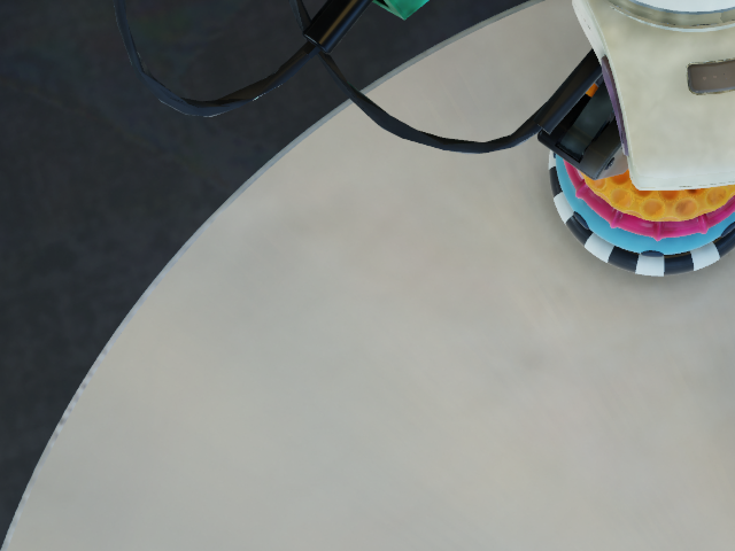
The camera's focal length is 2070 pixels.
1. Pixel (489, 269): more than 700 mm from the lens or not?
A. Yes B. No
A.
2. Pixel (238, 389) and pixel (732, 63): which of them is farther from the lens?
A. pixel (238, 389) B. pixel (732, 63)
A.
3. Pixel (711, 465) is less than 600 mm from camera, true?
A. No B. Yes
A.
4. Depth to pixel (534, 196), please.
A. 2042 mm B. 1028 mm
B.
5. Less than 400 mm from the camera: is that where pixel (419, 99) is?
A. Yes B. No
B.
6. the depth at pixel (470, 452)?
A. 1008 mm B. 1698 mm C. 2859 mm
A.
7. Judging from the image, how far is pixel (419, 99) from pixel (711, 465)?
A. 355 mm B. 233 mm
B.
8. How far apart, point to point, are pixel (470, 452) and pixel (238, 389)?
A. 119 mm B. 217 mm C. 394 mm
A.
